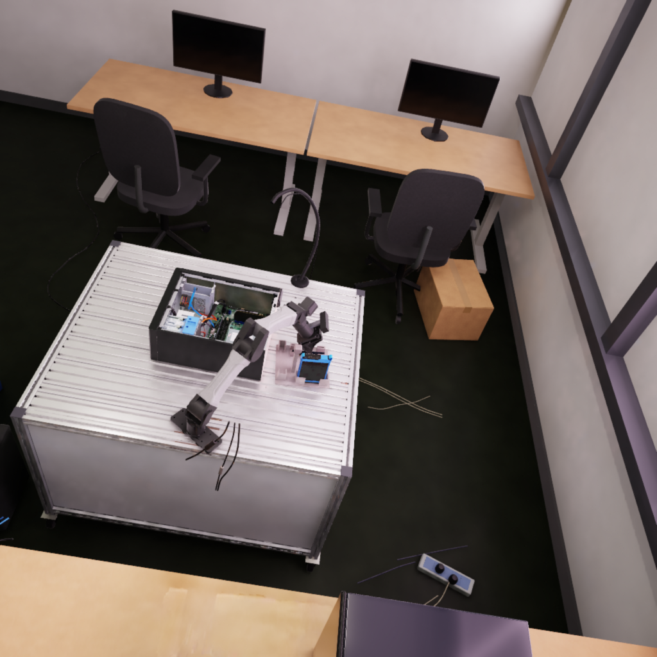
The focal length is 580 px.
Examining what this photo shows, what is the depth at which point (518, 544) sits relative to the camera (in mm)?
2872

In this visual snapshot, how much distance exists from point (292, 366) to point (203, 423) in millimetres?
461

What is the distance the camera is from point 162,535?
2622 mm

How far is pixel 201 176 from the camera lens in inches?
133.40

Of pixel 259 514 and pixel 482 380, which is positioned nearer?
pixel 259 514

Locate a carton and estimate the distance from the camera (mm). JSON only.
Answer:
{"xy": [455, 294], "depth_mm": 3644}

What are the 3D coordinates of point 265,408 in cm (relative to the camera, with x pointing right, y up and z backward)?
(-23.8, -30.0, -219.6)

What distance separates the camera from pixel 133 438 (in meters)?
2.014

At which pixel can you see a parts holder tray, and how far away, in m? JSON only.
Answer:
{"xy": [285, 369], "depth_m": 2.289}

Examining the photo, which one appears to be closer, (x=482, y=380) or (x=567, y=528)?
(x=567, y=528)

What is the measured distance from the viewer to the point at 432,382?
3.514 meters

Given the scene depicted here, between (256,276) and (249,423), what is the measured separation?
810 mm

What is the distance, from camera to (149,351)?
2279mm

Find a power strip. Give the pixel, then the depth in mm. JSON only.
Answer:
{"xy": [457, 579], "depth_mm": 2632}

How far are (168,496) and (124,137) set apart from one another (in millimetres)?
1948

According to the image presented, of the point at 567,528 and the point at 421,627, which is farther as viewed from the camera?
the point at 567,528

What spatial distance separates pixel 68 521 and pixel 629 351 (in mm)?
2589

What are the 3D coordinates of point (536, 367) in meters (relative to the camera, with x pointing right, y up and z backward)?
(1.248, -0.236, -3.500)

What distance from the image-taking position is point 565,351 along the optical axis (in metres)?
3.165

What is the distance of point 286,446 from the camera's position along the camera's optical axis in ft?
6.884

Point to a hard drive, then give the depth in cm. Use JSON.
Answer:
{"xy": [310, 365], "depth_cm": 222.6}
